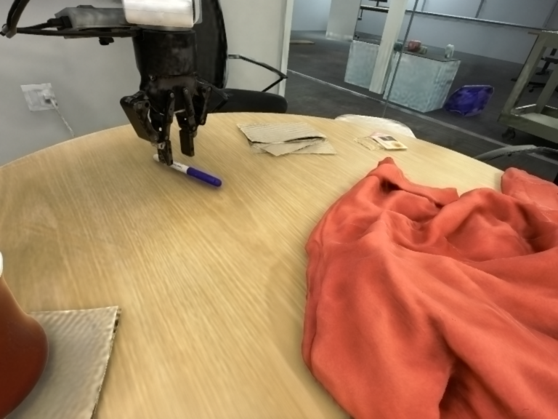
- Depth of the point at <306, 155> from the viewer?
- around 59 centimetres
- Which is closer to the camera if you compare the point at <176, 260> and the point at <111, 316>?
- the point at <111, 316>
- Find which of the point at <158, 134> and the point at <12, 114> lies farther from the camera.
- the point at <12, 114>
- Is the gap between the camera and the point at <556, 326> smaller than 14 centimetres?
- no
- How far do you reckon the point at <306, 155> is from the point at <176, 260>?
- around 33 centimetres
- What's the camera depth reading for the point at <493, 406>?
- around 19 centimetres
